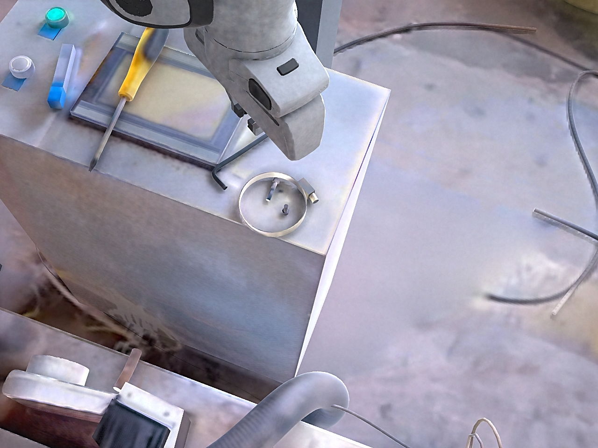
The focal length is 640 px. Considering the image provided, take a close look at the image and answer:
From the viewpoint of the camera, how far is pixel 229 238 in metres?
0.795

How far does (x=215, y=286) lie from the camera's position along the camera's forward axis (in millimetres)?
981

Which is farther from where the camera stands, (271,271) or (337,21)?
(337,21)

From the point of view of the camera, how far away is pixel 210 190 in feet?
2.499

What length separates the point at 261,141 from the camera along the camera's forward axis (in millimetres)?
789

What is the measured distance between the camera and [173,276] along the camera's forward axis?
3.337 ft

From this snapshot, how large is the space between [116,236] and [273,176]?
1.012 feet

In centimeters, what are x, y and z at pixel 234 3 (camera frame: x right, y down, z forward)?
(-5.3, -18.0, 52.2)

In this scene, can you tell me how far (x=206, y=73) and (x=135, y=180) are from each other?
6.86 inches

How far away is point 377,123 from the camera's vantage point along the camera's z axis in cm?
82.0

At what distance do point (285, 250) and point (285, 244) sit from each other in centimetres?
1.5

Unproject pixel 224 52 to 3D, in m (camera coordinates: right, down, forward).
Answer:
(-0.067, -0.156, 0.582)

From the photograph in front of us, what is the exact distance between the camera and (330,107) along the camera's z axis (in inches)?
32.48

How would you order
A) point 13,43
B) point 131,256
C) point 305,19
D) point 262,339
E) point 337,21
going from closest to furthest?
point 13,43, point 305,19, point 131,256, point 337,21, point 262,339

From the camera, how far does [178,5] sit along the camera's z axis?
51.8 centimetres

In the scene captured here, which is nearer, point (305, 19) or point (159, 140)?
point (159, 140)

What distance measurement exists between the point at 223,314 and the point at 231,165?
396 millimetres
